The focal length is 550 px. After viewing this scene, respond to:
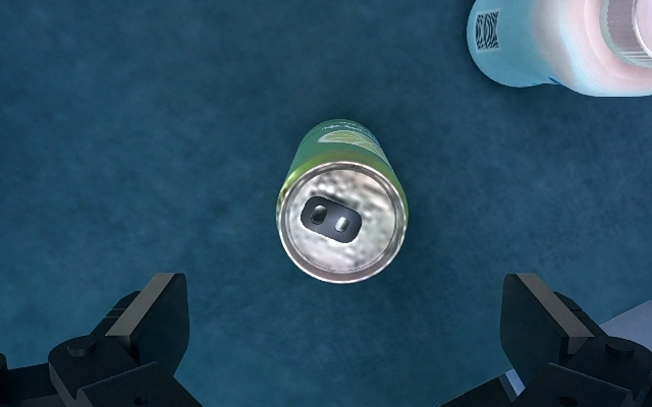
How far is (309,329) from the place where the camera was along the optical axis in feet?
1.29

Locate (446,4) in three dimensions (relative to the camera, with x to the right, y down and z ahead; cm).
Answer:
(7.4, -12.2, 33.7)

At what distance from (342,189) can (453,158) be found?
16.0cm

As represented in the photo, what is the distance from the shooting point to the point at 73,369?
97mm

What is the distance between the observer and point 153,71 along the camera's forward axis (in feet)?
1.15

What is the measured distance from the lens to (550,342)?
0.379 feet

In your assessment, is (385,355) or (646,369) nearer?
(646,369)

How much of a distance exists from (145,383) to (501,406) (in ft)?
1.59

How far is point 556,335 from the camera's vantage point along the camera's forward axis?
11.2 cm

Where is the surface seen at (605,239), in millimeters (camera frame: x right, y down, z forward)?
(191, 25, 374)

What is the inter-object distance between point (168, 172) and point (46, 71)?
98 millimetres

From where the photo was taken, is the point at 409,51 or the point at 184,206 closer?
the point at 409,51

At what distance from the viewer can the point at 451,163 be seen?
362mm

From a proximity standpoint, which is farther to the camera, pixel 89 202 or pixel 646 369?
pixel 89 202

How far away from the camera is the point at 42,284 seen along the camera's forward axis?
1.270 feet

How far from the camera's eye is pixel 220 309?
391mm

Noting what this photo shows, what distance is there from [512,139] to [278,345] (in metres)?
0.22

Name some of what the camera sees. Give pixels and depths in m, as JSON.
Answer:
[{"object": "green can", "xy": [358, 227], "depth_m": 0.225}]
